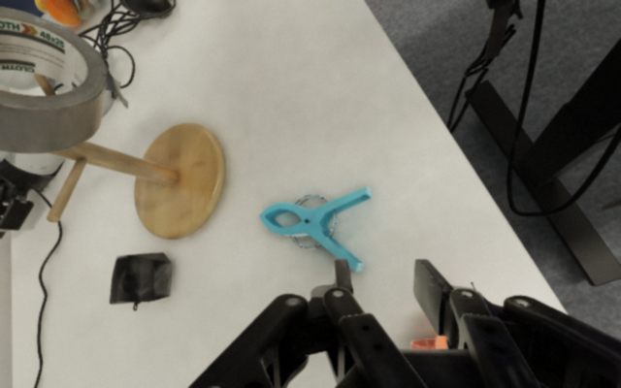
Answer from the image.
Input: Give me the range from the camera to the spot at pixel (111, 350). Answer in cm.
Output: Roughly 42.1 cm
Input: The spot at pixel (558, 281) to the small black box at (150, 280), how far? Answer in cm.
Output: Roughly 96.6 cm
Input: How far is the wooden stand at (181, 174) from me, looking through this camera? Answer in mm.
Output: Roughly 408 mm
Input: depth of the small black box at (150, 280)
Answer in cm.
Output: Roughly 36.2 cm
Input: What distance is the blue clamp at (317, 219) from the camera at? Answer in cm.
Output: Roughly 30.2 cm
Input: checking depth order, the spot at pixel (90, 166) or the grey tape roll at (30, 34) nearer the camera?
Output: The grey tape roll at (30, 34)
